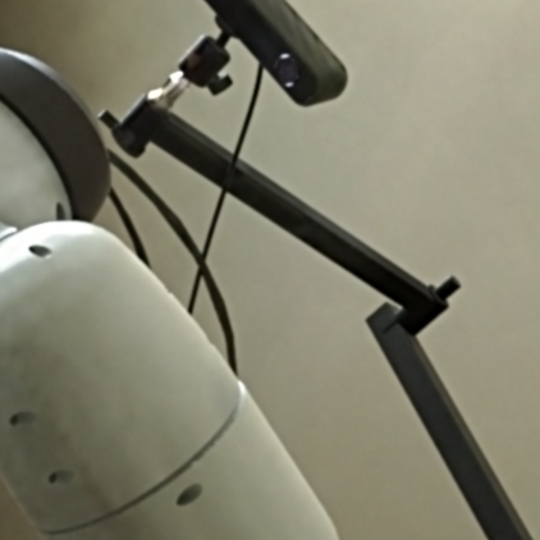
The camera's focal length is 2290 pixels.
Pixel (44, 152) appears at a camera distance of one hundred three centimetres.
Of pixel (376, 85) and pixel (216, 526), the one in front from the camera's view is pixel (216, 526).
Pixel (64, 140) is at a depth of one hundred three centimetres.
